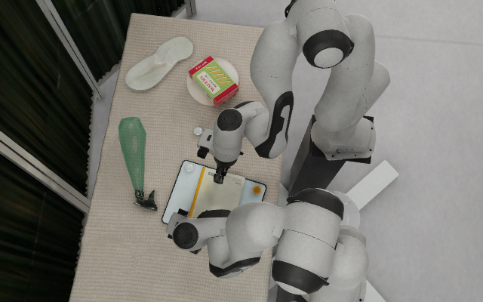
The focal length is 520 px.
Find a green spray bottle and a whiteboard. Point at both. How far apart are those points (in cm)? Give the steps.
Green spray bottle: pixel (137, 139), depth ~ 171.8 cm
Whiteboard: pixel (186, 180), depth ~ 175.5 cm
Offset across the image ~ 20.9 cm
Depth offset = 175.5 - 171.8 = 3.7 cm
Total distance = sqrt(offset across the image**2 + depth offset**2) = sqrt(20.9**2 + 3.7**2) = 21.2 cm
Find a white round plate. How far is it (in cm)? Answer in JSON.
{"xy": [199, 95], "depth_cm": 184.6}
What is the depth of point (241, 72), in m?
1.884
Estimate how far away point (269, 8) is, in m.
2.794
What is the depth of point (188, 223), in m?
1.344
